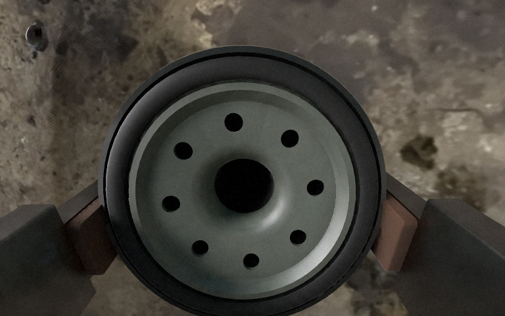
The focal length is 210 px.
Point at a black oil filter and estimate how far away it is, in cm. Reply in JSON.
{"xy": [260, 219], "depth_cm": 5.6}
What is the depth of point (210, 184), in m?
0.055
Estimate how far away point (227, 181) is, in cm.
8.2
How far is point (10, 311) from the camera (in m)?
0.033
